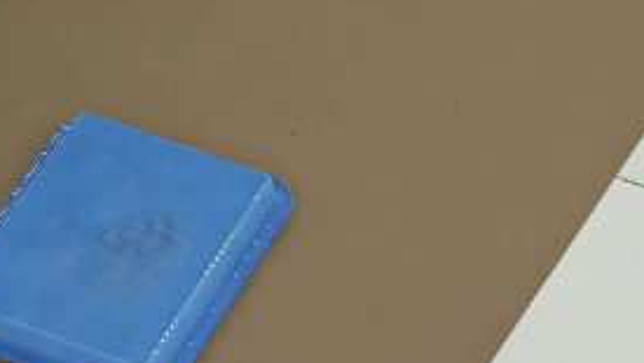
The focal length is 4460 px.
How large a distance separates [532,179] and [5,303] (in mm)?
561

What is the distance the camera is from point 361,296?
4421 mm

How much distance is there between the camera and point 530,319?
4395mm

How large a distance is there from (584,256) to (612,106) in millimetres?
219

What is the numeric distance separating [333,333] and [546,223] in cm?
26.0

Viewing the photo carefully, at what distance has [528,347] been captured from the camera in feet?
14.337

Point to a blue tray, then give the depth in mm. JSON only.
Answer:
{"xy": [134, 303], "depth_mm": 4367}

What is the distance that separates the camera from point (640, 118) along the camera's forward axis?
4594 millimetres

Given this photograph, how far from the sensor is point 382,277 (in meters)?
4.438

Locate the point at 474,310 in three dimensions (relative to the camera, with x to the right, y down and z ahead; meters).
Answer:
(0.150, 0.127, 4.408)

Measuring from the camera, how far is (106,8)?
469.9cm

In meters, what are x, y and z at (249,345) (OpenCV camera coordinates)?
(-0.071, 0.161, 4.376)

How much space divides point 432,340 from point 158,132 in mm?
396

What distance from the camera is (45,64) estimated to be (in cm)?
464.2

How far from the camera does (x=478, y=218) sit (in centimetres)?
449.2
